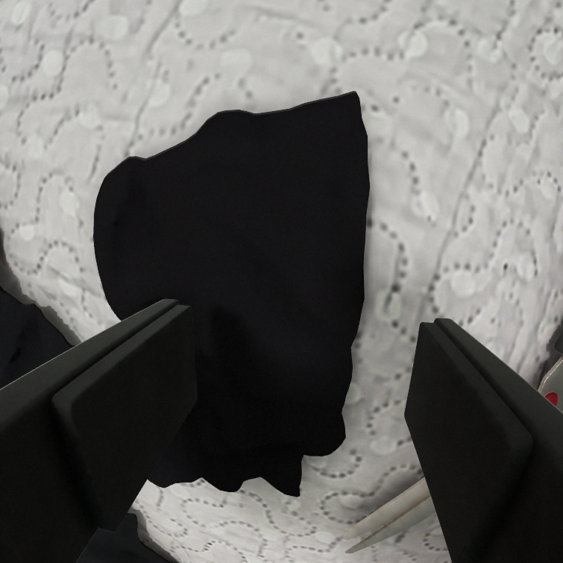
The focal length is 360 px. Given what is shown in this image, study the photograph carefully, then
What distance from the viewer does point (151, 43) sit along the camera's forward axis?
0.088 m

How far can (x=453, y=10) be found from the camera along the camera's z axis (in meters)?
0.076

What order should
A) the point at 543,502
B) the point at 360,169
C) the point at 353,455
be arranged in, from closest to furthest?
the point at 543,502 → the point at 360,169 → the point at 353,455

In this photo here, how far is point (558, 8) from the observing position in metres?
0.066

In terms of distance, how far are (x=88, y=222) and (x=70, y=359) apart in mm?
83

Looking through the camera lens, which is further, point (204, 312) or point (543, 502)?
point (204, 312)

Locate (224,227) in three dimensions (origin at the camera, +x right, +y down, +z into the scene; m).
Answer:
(-0.015, -0.014, 0.089)

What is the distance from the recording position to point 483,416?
3.5 cm

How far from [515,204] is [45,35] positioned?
169 millimetres

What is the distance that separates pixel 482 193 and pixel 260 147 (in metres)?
0.068

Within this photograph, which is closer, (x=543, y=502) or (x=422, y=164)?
(x=543, y=502)

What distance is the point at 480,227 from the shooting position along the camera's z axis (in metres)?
0.097

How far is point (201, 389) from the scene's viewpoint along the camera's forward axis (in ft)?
0.344

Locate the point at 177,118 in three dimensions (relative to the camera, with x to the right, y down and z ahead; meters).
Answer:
(-0.032, -0.048, 0.096)

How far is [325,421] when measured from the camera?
9.8 centimetres

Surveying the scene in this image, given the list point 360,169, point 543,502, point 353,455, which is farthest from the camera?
point 353,455

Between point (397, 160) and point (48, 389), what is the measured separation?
0.096 m

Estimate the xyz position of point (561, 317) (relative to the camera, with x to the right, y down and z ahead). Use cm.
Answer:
(10.3, 1.3, 10.3)

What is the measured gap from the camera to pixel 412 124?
9.2 cm

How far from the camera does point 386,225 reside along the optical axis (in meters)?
0.096

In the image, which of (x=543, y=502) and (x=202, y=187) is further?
(x=202, y=187)

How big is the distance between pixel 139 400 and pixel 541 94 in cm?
14.1
